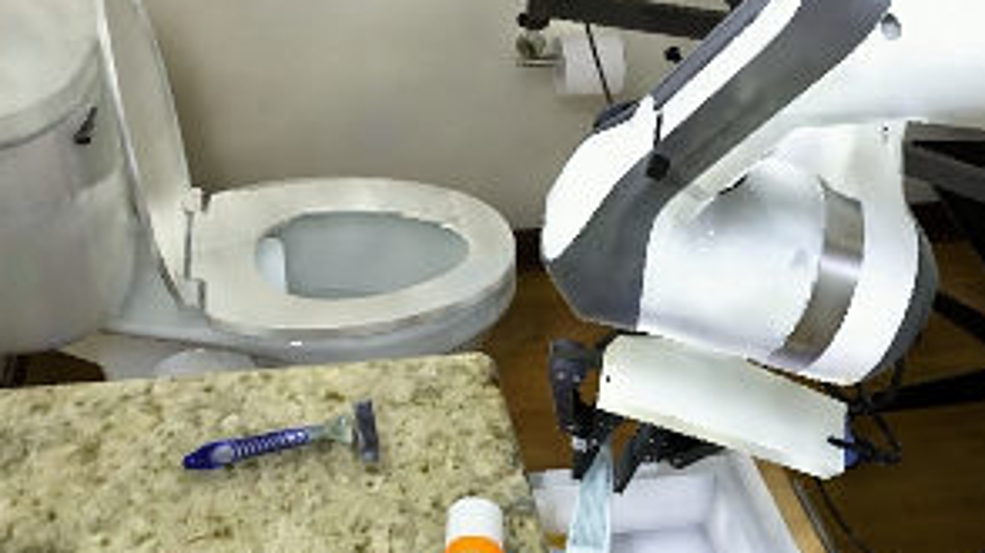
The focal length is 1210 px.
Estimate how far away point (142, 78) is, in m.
1.576
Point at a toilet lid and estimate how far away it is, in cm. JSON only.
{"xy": [159, 202], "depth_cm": 153.9}
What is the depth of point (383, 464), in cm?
79.1
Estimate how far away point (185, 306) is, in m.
1.524
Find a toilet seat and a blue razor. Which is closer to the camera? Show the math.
Toilet seat: at (484, 232), depth ≈ 170.0 cm
Blue razor: at (340, 430), depth ≈ 79.2 cm
Compare the depths: 79.2 < 170.0
Closer to the camera: blue razor
